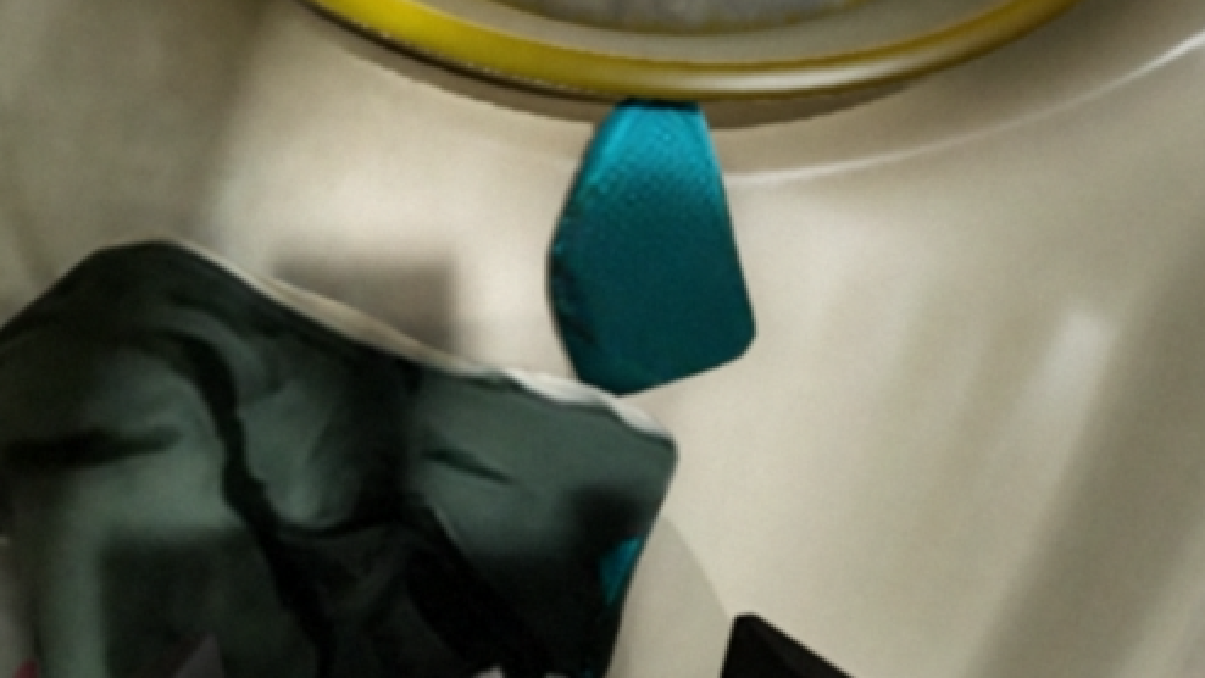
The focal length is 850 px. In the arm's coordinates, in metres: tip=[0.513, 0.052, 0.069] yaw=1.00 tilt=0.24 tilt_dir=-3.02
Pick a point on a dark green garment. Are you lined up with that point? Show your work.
Dark green garment: pixel (379, 571)
Going straight down, the gripper lands at: (533, 436)
Offset right in the picture ≈ -0.035 m
Offset up in the picture ≈ -0.031 m
Picture right, in the arm's axes = (cos(yaw), sin(yaw)) = (cos(1.00), sin(1.00)) = (0.540, 0.841)
Picture up, in the arm's axes = (-sin(yaw), cos(yaw)) = (-0.841, 0.540)
Move = offset right × picture right + offset up × picture up = -0.035 × (0.540, 0.841) + (-0.031) × (-0.841, 0.540) = (0.007, -0.046) m
New position = tip + move = (0.513, 0.052) + (0.007, -0.046) = (0.520, 0.006) m
Distance to move = √(0.007² + (-0.046)²) = 0.047 m
Lined up (within 0.02 m)? 0.047 ≥ 0.02, so no
